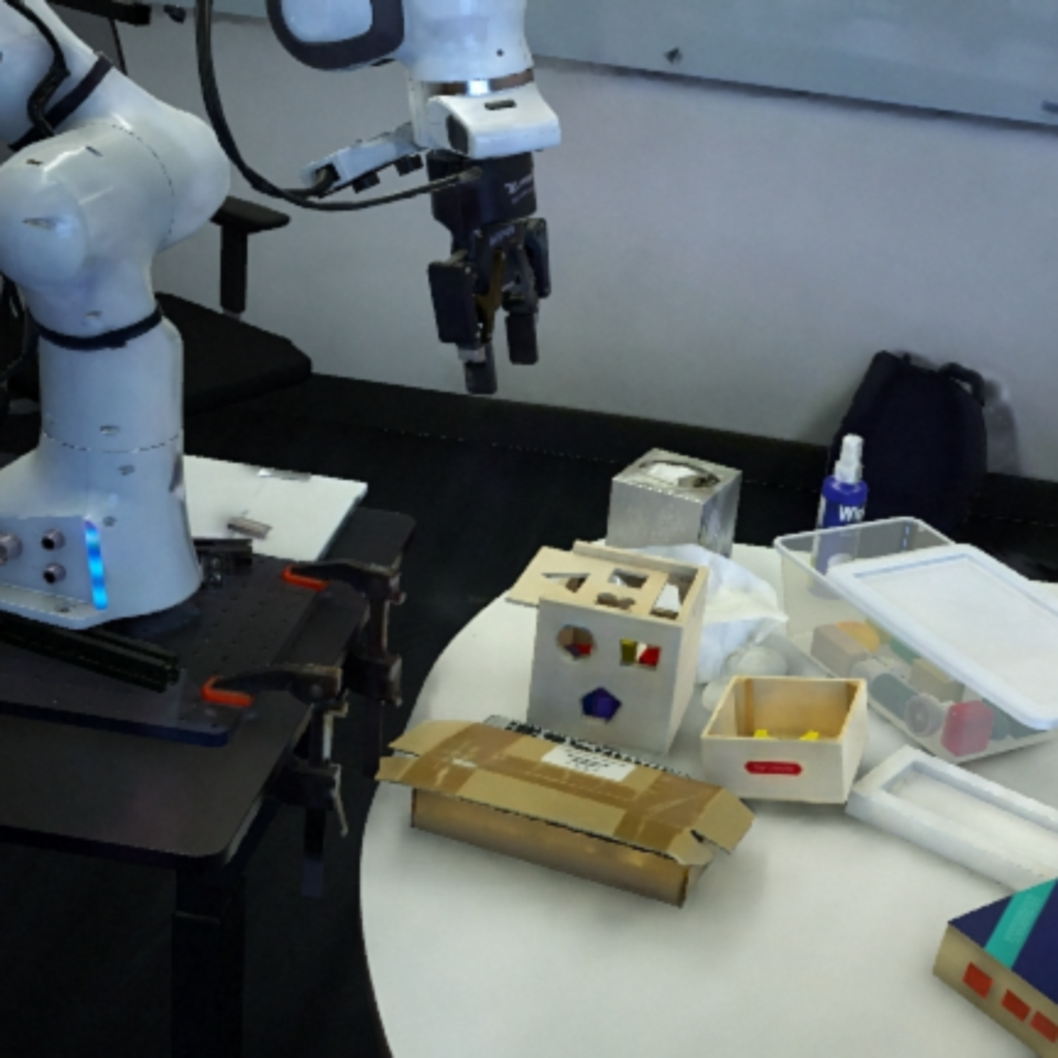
what's the real distance the brown cardboard box at [488, 809] to the small wooden box at [755, 709]
[metres] Round it.
approximately 0.3m
Range to the wooden shape sorter cube at [650, 728] (metres)? Round it.
approximately 1.8m
How long is the brown cardboard box at [488, 809] from one end to the other (metres)? Round it.
approximately 0.3m
